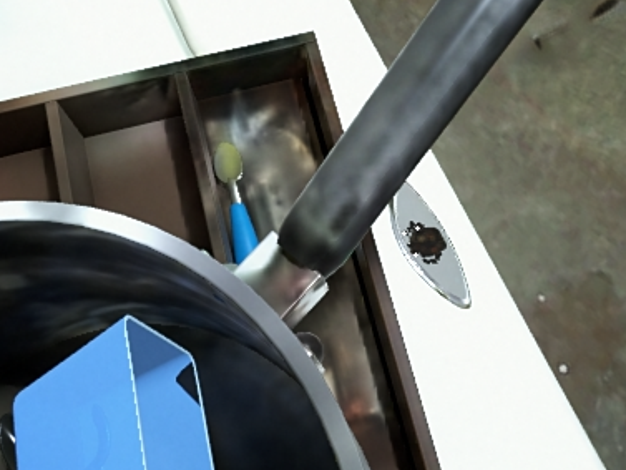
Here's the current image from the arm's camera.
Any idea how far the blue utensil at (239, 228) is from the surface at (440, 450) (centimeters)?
16 cm
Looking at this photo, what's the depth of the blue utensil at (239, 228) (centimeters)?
40 cm
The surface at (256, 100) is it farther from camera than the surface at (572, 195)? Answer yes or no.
No
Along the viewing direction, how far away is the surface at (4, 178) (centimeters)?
44 cm
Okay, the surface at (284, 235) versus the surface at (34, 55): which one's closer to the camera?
The surface at (284, 235)
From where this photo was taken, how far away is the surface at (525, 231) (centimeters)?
134 cm
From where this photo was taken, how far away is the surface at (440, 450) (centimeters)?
41 cm
